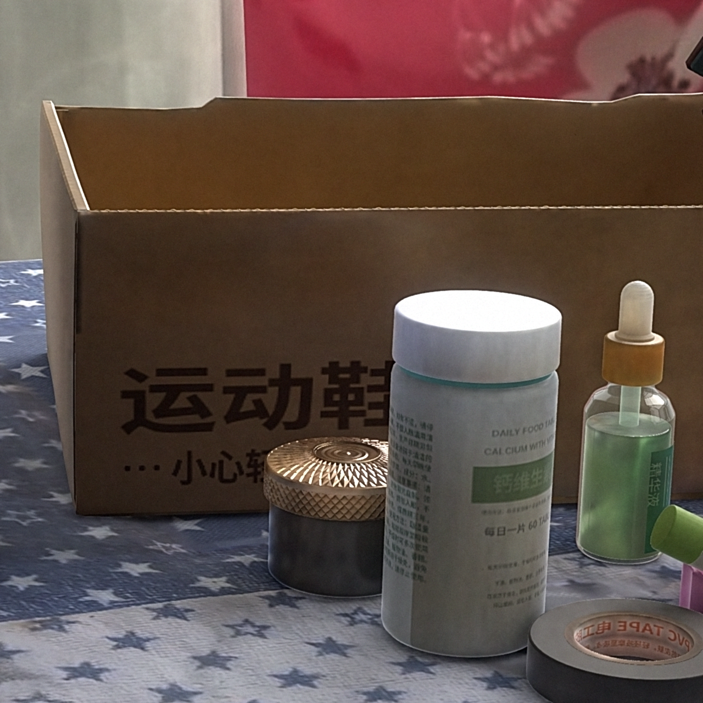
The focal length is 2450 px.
Which one is more in the foreground, the spot at pixel [699, 636] or the spot at pixel [687, 277]?
A) the spot at pixel [687, 277]
B) the spot at pixel [699, 636]
B
Camera distance of the white bottle located at [440, 580]?
A) 71.6 cm
B) 339.1 cm
C) 32.9 cm
D) 155.8 cm
A
Is the spot at pixel [161, 74] more remote from the camera than the spot at pixel [322, 577]?
A) Yes
B) No
A
Find the difference in distance from the camera, the spot at pixel [697, 370] versus the spot at pixel [542, 587].
A) 12.4 cm
B) 22.0 cm
C) 7.0 cm
A
depth of the spot at pixel [544, 665]
A) 152.1 cm
B) 332.7 cm
C) 69.5 cm
D) 727.7 cm
C
